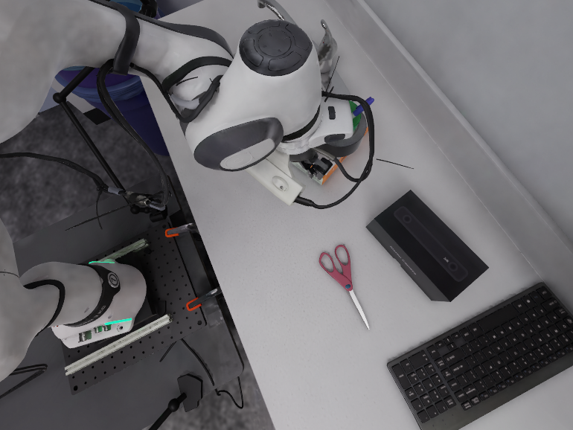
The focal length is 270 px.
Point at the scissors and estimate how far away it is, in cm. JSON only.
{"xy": [347, 284], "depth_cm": 58.5}
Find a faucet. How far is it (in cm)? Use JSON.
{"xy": [324, 49], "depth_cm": 67.6}
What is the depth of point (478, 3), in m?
0.461
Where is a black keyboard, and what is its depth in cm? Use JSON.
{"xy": [507, 344], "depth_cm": 52.2}
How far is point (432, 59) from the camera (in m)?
0.596
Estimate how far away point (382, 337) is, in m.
0.557
